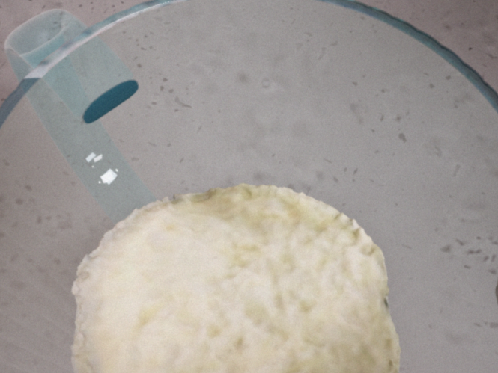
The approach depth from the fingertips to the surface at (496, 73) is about 13.2 centimeters.
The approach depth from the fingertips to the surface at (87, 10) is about 15.5 centimeters.
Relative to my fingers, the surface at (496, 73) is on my right.
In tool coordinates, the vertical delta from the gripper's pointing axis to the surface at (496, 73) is 1.0 centimeters up.
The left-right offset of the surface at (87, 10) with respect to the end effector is 5.8 centimeters to the left.
